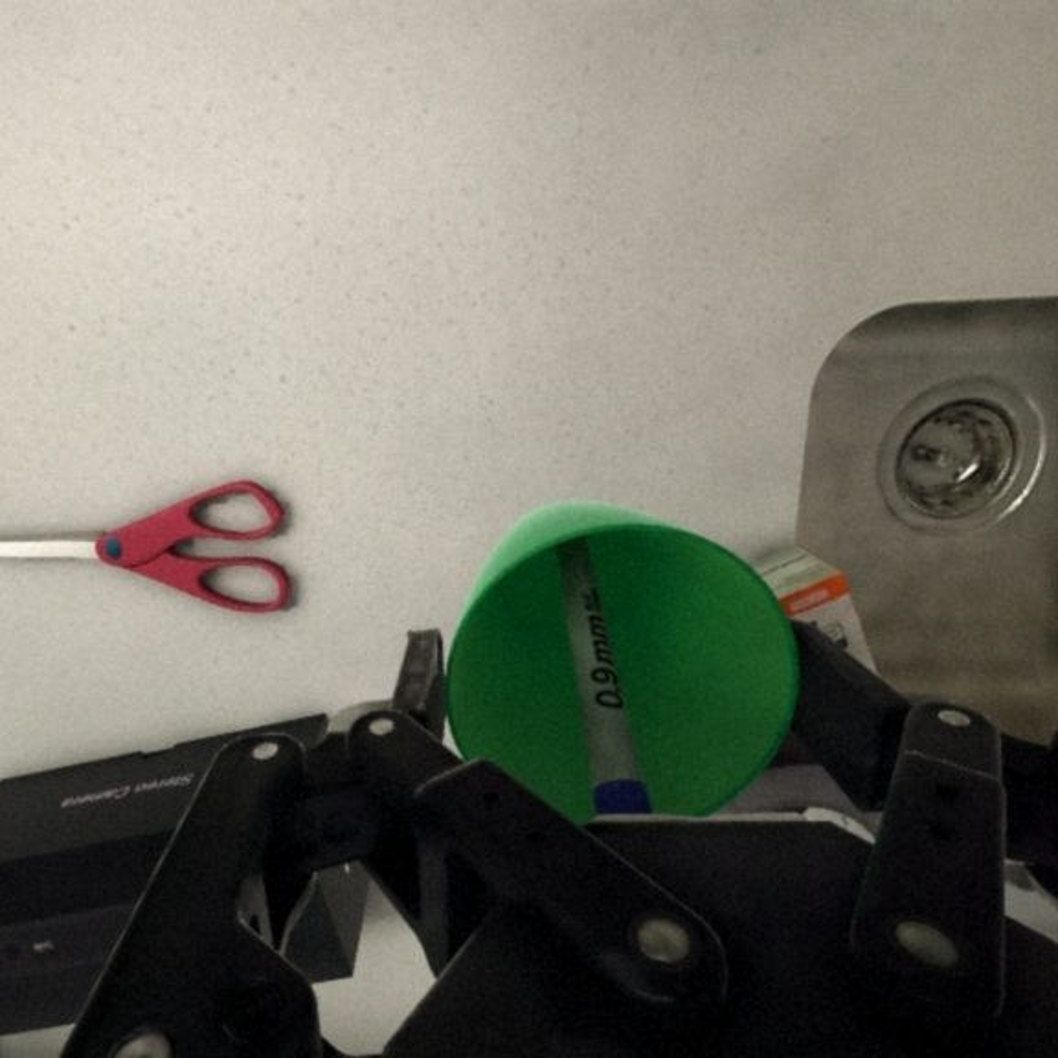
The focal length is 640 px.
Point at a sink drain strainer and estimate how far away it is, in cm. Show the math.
Location: (956, 441)
Edge pixels: (898, 460), (1009, 460)
Size in the image = 1009 - 898 = 111 px
True size ~ 8.0 cm
Depth = focal length * true size / size in the image = 640 * 8.0 / 111 = 46.1 cm
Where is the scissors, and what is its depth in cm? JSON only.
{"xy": [146, 542], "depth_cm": 32.5}
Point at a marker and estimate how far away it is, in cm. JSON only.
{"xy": [603, 702], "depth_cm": 15.9}
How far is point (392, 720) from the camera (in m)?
0.111
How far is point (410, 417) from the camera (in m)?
0.313
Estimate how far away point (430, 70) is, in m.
0.272
